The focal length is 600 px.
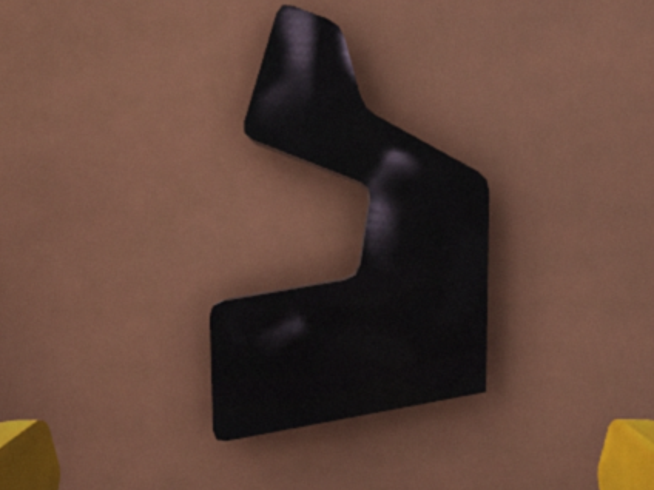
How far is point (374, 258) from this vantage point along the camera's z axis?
0.135 meters

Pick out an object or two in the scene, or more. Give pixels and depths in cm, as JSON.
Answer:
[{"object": "black hooked block", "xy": [406, 265], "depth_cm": 13.5}]

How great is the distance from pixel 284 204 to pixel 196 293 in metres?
0.030

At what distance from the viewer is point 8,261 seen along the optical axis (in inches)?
5.66

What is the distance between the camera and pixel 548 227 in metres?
0.144

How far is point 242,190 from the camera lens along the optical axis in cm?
14.4

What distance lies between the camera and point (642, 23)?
14.3 centimetres

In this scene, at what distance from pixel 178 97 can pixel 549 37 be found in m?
0.091

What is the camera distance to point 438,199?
13.5 centimetres

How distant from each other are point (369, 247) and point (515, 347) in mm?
44

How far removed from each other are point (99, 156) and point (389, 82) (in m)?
0.072

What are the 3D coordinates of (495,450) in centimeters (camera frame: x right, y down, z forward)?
(4.1, 5.0, 14.4)

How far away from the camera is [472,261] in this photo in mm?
135

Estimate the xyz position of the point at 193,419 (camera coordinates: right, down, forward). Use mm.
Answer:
(-32, 42, 144)

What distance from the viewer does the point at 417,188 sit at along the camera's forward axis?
5.30 inches
